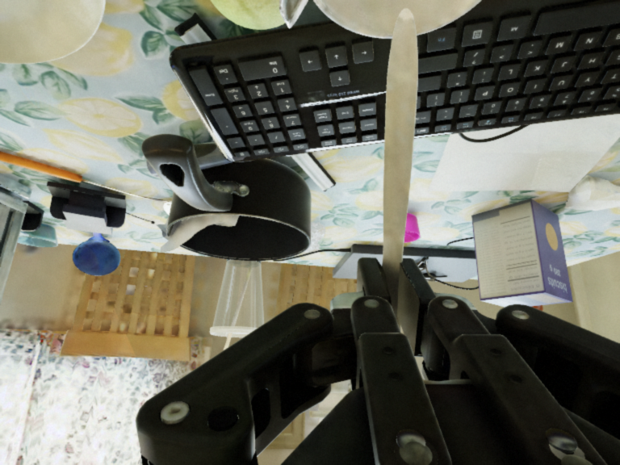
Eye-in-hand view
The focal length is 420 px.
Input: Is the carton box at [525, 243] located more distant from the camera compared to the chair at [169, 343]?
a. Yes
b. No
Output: b
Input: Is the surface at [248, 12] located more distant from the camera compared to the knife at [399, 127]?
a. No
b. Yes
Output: b
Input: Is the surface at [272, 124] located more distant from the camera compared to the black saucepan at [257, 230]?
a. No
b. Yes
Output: a
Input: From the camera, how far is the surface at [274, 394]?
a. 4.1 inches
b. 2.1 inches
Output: a
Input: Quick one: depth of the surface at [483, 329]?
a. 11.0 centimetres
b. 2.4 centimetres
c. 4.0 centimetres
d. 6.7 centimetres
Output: a
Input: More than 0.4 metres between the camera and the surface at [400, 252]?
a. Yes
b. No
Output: b
